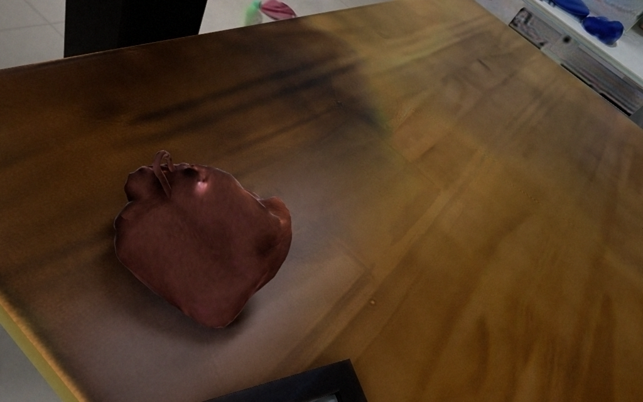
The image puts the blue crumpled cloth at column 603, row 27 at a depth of 116.9 cm.
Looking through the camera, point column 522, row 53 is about 88.2 cm away.
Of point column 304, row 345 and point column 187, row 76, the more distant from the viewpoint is point column 187, row 76.
